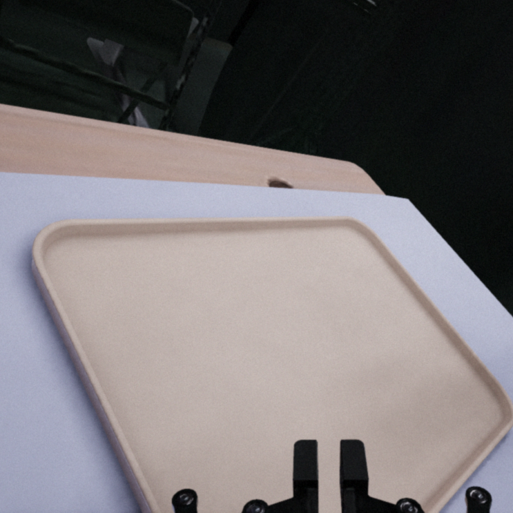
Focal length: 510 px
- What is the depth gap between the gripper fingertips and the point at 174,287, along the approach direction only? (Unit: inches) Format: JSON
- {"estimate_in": 6.7}
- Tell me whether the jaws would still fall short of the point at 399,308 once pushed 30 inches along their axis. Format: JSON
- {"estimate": false}
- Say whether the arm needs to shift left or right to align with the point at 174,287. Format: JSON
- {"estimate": "left"}
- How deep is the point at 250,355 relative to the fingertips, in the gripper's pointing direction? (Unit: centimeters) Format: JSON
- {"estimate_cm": 15.5}
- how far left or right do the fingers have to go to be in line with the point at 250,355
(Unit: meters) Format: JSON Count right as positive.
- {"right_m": -0.045}
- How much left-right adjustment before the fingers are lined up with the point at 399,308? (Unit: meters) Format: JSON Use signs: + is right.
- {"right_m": 0.085}
